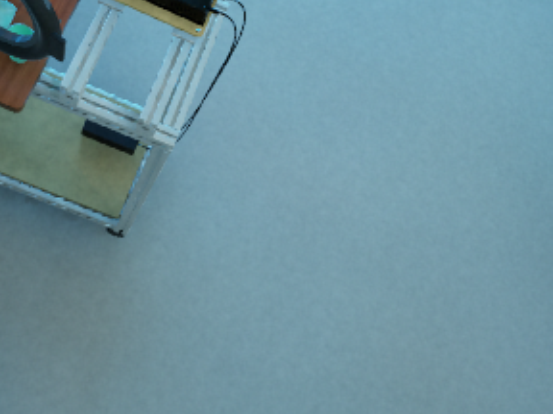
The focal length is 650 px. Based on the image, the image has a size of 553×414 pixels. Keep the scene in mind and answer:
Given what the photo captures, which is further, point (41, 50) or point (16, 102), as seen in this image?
point (16, 102)

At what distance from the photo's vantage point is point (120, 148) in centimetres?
181.8

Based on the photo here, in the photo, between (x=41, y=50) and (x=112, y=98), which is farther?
(x=112, y=98)

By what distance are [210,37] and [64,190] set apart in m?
0.66

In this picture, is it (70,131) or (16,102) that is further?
(70,131)

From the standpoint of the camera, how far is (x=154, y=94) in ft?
3.98

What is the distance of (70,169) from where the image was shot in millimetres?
1766

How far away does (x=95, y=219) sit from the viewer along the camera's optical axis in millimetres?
1773

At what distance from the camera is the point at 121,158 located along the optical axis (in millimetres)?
1831

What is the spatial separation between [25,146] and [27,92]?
62.2cm

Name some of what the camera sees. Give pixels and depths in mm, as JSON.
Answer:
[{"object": "grey washing machine door", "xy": [10, 8], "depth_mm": 968}]

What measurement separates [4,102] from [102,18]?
256mm

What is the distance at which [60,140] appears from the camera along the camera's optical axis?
5.845 feet

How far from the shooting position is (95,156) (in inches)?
71.03

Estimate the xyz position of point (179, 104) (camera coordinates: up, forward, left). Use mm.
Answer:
(210, 1304, 200)

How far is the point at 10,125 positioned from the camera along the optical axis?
174.4 cm

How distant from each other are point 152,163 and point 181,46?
0.857 ft

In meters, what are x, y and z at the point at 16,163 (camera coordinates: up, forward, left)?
(0.118, 1.717, 0.710)
